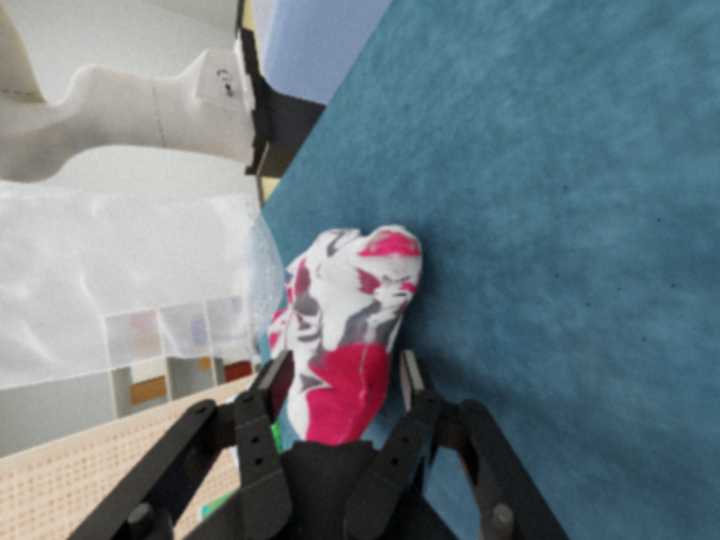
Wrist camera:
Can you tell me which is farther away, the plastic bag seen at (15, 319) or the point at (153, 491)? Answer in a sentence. Of the pair the plastic bag seen at (15, 319) and the point at (153, 491), the one farther out is the plastic bag seen at (15, 319).
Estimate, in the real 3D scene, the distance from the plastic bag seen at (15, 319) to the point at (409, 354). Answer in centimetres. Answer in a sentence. The actual distance between the plastic bag seen at (15, 319) and the point at (409, 354) is close to 28cm.
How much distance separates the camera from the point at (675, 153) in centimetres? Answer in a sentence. From the lens, the point at (675, 153) is about 7cm away.
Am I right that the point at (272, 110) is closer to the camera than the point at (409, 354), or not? no
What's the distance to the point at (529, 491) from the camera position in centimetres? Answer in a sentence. Along the camera's viewing axis, the point at (529, 491) is 8cm out.
